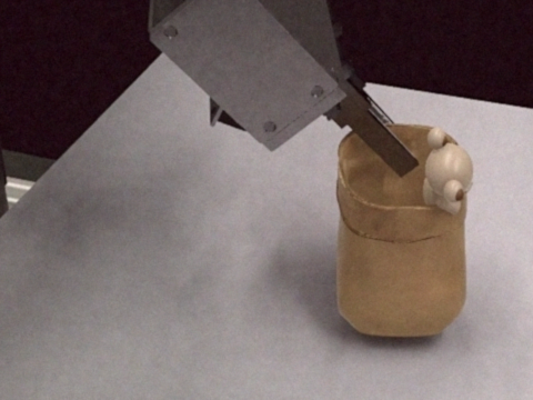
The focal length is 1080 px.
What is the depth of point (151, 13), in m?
0.436
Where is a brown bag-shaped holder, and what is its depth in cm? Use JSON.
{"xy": [378, 208], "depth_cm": 48.8}
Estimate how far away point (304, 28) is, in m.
0.452
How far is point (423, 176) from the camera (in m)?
0.559
